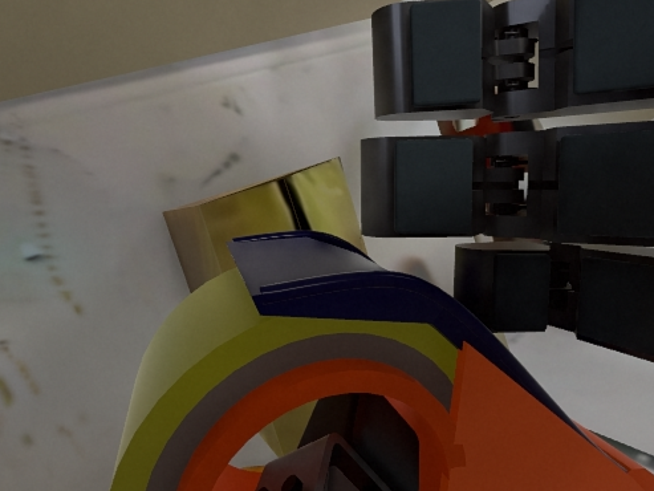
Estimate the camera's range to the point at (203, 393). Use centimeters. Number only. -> 8.6
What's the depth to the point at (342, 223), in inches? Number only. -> 8.8
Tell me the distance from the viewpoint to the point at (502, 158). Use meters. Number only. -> 0.105
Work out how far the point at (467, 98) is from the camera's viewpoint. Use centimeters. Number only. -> 9.1
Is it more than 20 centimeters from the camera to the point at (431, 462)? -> nope
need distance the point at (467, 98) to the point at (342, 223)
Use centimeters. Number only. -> 13.5
